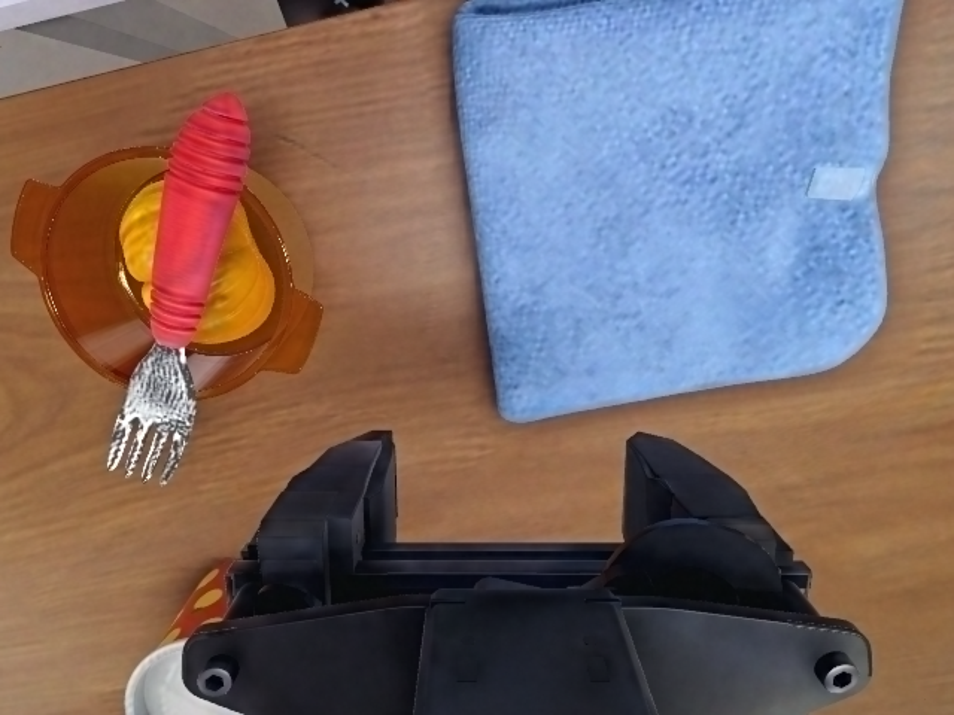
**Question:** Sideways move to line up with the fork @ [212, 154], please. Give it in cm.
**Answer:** Left 8.5 cm.

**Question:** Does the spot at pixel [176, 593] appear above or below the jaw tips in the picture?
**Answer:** Below.

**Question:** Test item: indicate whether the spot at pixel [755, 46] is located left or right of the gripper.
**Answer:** Right.

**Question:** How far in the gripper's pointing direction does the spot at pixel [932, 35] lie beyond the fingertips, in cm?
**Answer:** 10.6 cm.

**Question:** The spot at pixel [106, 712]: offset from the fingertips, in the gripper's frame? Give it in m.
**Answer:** Left 0.185 m, down 0.177 m, forward 0.130 m.

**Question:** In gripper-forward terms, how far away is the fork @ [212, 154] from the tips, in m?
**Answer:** 0.059 m.

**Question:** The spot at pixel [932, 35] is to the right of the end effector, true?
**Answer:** Yep.

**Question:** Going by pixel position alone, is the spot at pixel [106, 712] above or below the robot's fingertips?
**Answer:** Below.

